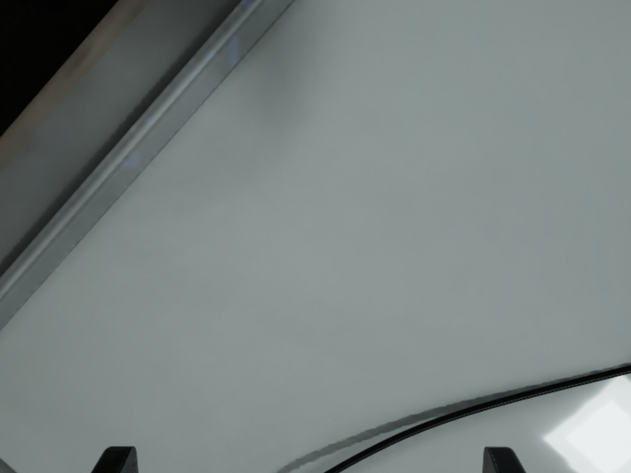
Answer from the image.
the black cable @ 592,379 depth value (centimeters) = 31.0
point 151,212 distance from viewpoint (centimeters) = 31.7
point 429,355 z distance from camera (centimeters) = 31.8
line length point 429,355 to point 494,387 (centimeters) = 3.6
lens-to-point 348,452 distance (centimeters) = 33.3
